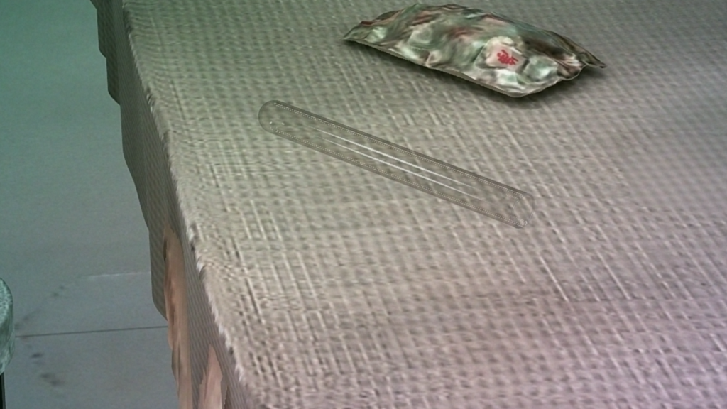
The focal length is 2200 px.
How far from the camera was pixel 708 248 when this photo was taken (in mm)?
1185

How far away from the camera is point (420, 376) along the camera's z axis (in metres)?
1.05

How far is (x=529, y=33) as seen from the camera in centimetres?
141.6

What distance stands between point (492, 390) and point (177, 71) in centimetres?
44.6

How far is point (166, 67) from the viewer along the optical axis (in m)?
1.42

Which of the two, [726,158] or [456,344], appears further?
[726,158]

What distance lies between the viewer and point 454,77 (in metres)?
1.41

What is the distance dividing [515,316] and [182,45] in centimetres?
42.7

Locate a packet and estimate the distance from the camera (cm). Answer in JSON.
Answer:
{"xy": [476, 57], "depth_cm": 139.5}

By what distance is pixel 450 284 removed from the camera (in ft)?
3.74

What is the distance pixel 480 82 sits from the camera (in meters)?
1.38

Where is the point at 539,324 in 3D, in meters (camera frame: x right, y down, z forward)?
(0.088, 0.060, 1.102)

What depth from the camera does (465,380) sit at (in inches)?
41.27

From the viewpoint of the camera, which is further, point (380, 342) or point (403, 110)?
point (403, 110)

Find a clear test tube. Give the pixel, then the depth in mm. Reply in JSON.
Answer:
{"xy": [396, 161], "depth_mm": 1244}

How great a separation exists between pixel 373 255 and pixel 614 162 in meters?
0.19

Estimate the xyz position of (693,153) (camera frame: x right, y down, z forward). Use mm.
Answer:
(196, -30, 1304)

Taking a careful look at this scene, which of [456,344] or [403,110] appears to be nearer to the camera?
[456,344]

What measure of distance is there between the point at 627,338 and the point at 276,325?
17.4 cm
